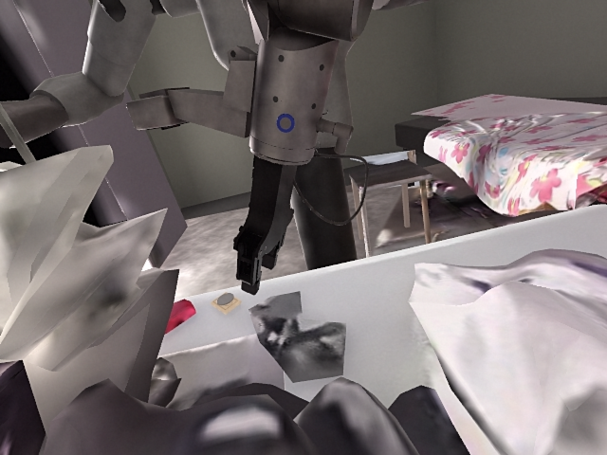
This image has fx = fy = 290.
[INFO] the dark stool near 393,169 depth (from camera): 65 inches.
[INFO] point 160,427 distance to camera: 5 inches.
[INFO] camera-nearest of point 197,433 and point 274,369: Point 197,433.
